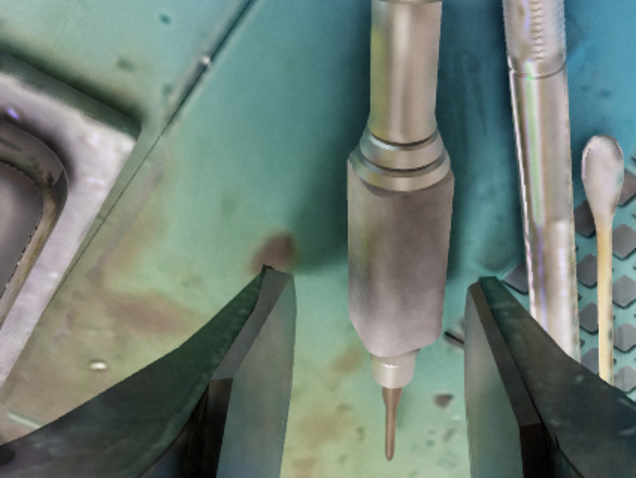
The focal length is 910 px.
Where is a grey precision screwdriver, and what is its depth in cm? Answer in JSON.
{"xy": [418, 175], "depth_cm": 12.7}
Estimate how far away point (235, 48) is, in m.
0.130
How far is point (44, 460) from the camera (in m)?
0.074
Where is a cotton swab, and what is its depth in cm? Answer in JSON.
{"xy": [602, 174], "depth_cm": 13.5}
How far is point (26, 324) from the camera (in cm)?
15.9
